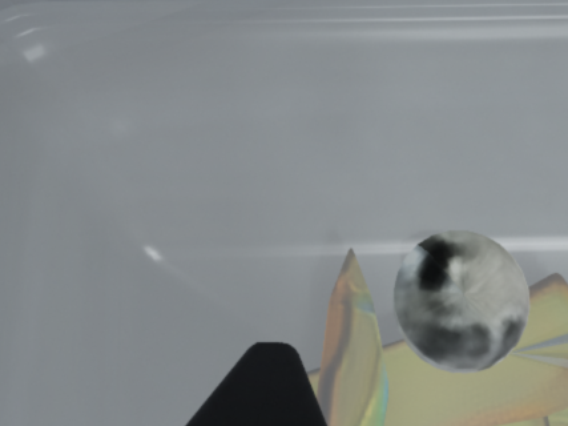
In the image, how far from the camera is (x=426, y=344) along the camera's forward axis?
15.6cm

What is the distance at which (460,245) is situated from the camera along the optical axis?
0.521 ft

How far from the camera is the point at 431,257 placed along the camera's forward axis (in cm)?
15.9

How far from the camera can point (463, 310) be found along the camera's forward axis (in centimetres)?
15.5

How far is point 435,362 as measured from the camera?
0.16 metres

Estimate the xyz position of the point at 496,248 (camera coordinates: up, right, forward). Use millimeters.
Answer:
(-5, 29, 159)

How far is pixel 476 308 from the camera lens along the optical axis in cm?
15.5

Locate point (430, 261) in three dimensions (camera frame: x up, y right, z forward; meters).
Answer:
(-0.007, 0.020, 0.158)

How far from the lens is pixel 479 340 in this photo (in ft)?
0.51

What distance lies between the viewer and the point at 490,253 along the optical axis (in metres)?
0.16

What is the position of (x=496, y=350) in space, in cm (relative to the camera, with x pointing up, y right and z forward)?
(-1.8, 2.8, 15.5)

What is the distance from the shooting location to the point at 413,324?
0.16m
